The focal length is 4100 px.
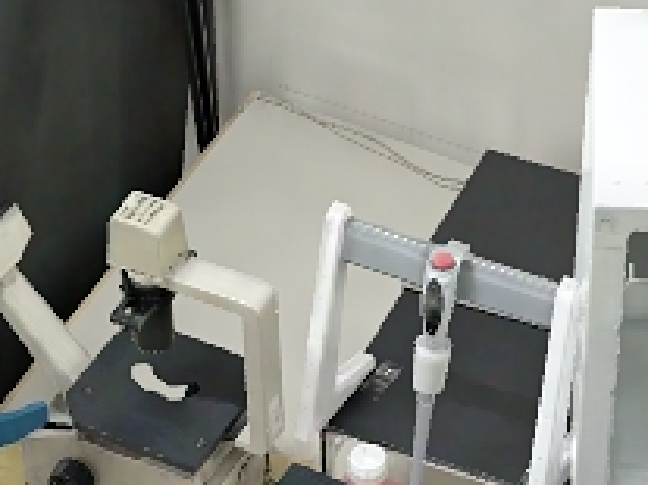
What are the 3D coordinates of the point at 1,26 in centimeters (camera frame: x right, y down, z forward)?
(-36.6, -24.5, 466.7)

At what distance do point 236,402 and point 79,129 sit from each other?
0.566m

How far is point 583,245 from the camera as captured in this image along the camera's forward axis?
4255 millimetres

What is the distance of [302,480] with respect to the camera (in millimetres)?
4427

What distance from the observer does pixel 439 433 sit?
4478 millimetres

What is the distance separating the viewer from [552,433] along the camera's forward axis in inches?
169.65

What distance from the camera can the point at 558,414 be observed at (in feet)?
14.131

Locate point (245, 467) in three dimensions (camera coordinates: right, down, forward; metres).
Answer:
(-0.086, 0.249, 4.526)

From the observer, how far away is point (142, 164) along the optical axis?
5063 mm

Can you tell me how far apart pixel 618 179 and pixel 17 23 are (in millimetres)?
916

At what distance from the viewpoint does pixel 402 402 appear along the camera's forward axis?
177.77 inches

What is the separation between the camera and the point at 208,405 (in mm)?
4482

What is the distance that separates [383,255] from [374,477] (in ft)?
0.827

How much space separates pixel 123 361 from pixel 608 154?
704mm

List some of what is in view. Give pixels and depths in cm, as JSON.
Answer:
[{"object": "beige microscope", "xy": [129, 467], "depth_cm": 453.7}, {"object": "white pipette", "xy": [427, 380], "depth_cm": 433.1}, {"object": "white capped bottle", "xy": [374, 461], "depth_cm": 440.8}]
